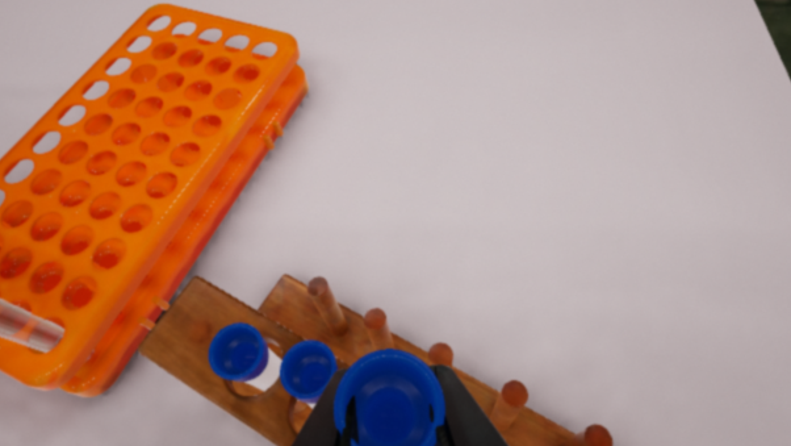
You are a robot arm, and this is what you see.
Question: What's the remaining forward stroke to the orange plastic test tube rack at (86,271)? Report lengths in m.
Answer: approximately 0.152 m

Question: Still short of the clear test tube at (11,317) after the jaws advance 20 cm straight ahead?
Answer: nope

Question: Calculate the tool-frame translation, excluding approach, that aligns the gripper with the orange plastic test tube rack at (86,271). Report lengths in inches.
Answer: 5.8 in left, then 2.6 in down

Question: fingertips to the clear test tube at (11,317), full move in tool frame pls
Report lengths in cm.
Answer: 15.4 cm left, then 6.1 cm down, then 10.9 cm forward

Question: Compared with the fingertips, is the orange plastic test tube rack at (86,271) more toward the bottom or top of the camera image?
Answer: top

